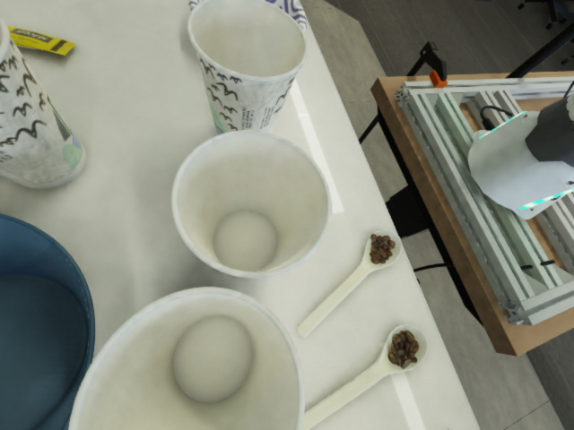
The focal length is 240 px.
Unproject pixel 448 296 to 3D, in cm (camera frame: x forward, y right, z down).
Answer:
(123.9, 82.7, 41.4)

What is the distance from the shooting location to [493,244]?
1.385 ft

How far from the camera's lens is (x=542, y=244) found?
0.496 m

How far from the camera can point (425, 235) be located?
133.9 centimetres

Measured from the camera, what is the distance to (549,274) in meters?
0.428

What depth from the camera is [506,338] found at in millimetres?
410

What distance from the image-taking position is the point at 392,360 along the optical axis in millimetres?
220

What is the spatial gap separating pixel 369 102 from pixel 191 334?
5.794 ft

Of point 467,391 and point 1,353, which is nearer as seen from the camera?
point 1,353

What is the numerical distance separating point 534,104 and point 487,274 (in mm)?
576

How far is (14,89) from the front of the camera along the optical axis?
145 mm

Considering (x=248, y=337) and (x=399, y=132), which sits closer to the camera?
(x=248, y=337)

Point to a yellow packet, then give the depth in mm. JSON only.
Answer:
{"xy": [41, 41], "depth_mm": 259}

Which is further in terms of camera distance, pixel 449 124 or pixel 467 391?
pixel 467 391

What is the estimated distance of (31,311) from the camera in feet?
0.599

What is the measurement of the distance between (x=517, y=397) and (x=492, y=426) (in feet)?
0.659

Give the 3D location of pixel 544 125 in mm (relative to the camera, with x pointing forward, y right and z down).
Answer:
(348, 369, -128)

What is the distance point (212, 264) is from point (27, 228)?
0.416ft

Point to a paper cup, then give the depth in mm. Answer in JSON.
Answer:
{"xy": [260, 222], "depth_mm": 237}
